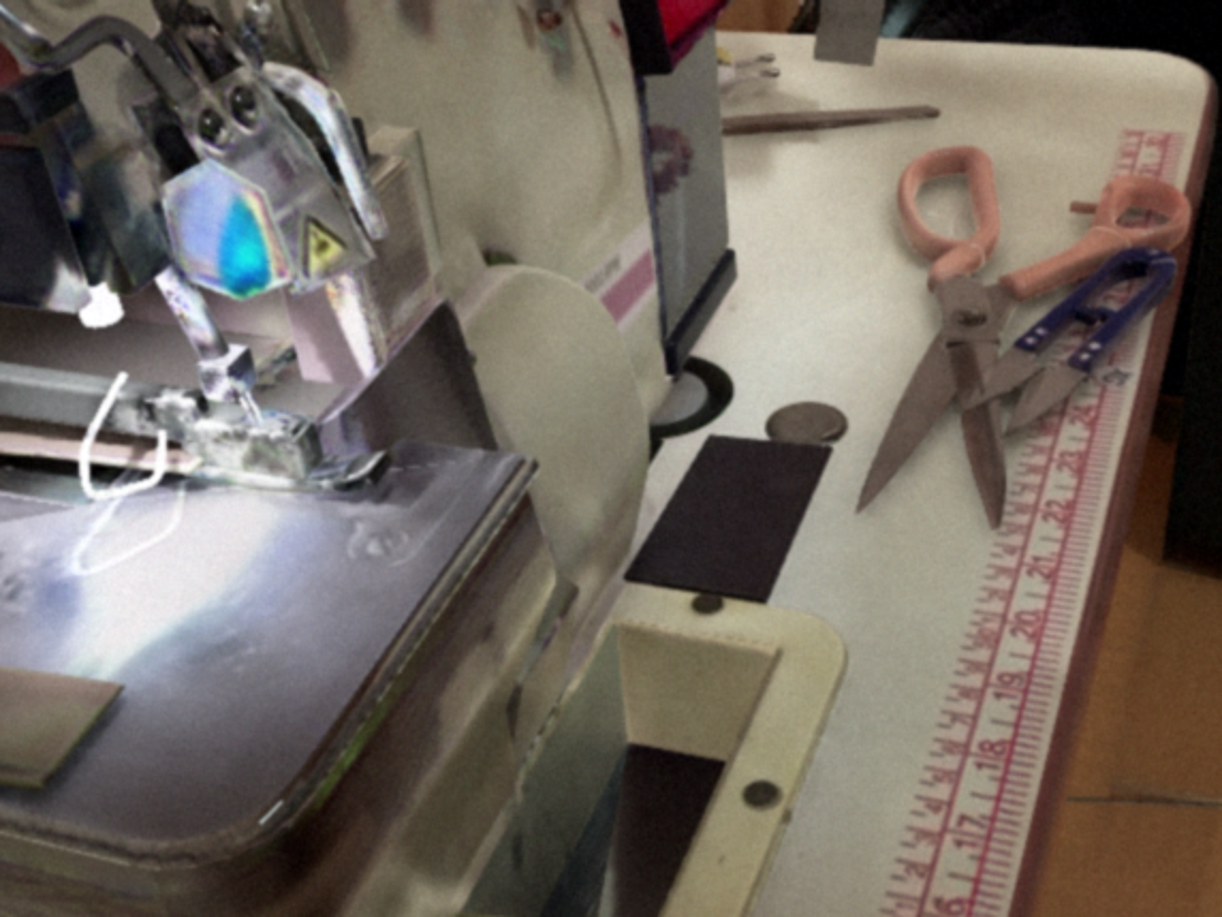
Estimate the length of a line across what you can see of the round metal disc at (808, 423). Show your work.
True span ≈ 2.6 cm
Edge pixels: (767, 420), (848, 426)
Span in the image = √((848 - 767)² + (426 - 420)²) = 81 px
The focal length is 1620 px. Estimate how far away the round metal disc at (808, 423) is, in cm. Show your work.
Distance = focal length · true span / span in the image = 1620 · 2.6 / 81 = 52.0 cm
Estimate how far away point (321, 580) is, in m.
0.302
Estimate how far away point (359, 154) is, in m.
0.300
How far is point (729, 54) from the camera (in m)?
0.733
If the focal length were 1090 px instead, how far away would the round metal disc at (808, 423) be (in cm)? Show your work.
Distance = focal length · true span / span in the image = 1090 · 2.6 / 81 = 35.0 cm
